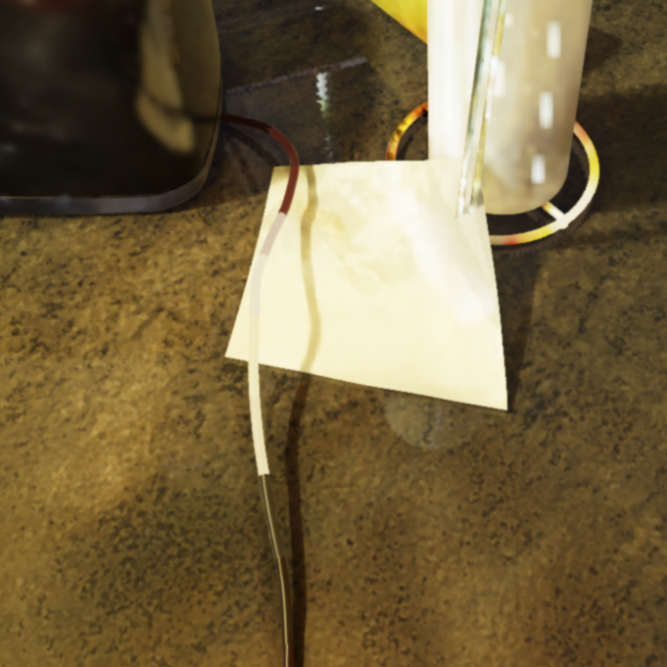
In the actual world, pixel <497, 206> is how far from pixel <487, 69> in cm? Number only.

11.6

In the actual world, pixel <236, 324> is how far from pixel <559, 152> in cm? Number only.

21.1

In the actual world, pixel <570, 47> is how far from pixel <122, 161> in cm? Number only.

25.8

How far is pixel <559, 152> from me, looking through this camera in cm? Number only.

69.4

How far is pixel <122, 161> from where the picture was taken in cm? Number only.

68.9

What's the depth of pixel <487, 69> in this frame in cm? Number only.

61.8

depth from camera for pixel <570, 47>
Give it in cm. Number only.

61.8

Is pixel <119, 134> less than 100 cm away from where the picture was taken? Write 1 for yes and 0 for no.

1

